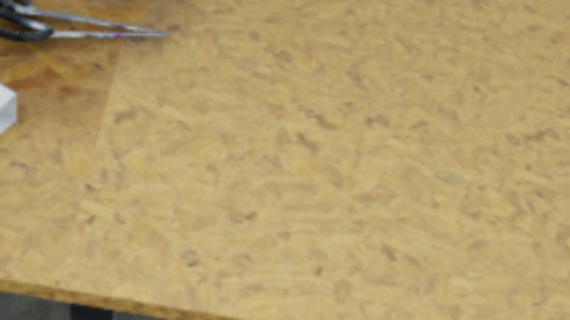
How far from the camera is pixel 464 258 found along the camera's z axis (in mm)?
896

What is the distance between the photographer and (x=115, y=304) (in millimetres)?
809

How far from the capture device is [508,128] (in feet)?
3.335

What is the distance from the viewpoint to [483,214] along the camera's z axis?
3.067ft

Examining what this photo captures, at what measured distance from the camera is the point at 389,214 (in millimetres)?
914

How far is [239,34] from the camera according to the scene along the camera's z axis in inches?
40.82

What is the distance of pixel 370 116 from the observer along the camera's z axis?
39.10 inches

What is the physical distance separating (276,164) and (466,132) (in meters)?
0.200

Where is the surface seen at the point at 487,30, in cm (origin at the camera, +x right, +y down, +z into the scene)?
(21.7, -13.8, 111.3)

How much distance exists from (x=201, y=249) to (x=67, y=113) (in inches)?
7.41

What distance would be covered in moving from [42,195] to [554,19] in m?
0.607

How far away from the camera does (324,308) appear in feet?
2.734

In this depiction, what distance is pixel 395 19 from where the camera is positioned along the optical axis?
3.599 ft

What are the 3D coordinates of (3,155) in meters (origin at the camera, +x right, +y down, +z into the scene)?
(-0.245, -0.004, 0.877)

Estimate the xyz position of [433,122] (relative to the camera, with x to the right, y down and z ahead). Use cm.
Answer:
(14.4, -3.6, 100.3)
